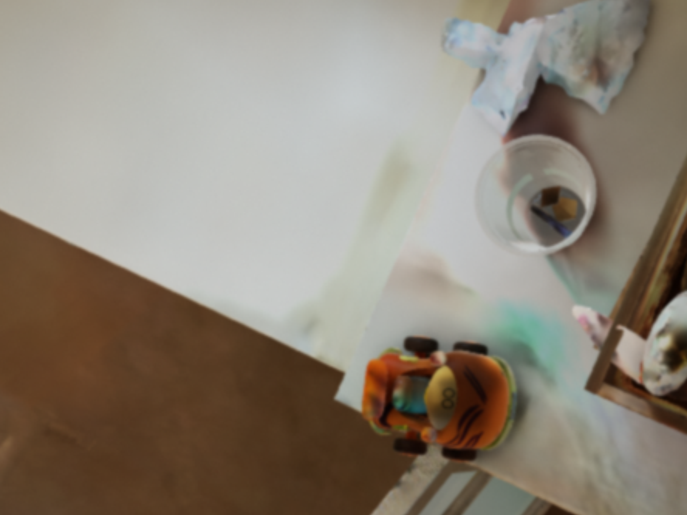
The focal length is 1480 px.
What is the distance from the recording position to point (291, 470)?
2.405m

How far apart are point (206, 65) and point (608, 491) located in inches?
26.03

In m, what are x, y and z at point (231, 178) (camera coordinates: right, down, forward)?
(-0.119, -0.084, 1.562)

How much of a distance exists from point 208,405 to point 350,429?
0.253 metres

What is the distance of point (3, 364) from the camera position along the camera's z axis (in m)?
2.597

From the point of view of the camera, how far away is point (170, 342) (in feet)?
8.197

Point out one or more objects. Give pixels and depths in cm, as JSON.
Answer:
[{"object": "crumpled tissue", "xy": [591, 73], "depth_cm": 121.8}, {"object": "clear plastic tumbler", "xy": [503, 215], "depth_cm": 119.3}, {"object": "orange toy car", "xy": [451, 388], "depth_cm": 118.3}]

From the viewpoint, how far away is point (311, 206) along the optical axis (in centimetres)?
153.0

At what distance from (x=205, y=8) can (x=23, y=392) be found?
1.180 metres

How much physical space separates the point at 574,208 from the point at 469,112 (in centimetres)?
12.9

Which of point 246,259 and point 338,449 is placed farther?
point 338,449

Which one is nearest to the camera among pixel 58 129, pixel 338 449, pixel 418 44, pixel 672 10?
pixel 672 10

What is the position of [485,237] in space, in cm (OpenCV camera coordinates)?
(12.0, -1.7, 125.3)

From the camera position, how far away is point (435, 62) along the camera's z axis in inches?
59.29

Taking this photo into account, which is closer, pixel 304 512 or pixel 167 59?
pixel 167 59

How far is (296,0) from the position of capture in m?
1.561

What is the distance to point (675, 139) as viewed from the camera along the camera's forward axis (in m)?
1.211

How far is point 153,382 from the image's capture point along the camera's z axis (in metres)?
2.500
